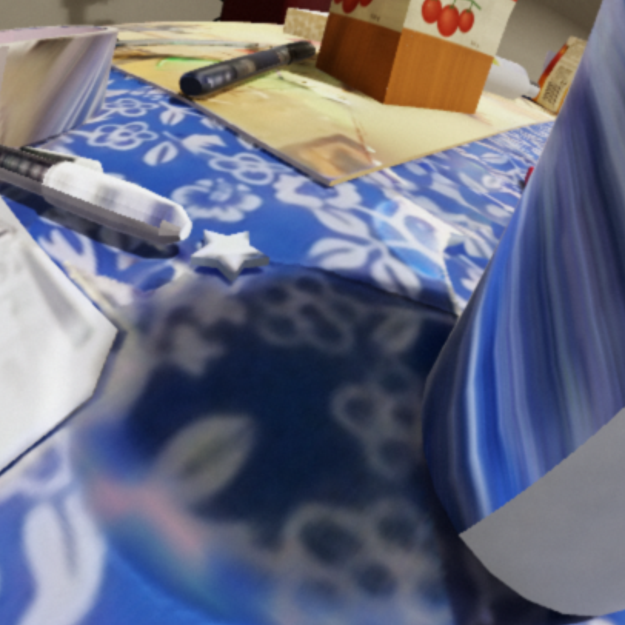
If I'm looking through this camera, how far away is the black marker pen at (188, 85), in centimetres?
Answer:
around 13.2 centimeters
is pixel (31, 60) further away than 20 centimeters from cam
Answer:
no
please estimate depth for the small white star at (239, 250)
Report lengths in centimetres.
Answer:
around 7.6 centimeters
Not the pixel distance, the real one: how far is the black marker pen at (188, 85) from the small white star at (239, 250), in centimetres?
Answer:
around 9.5 centimeters
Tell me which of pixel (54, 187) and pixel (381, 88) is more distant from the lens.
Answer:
pixel (381, 88)
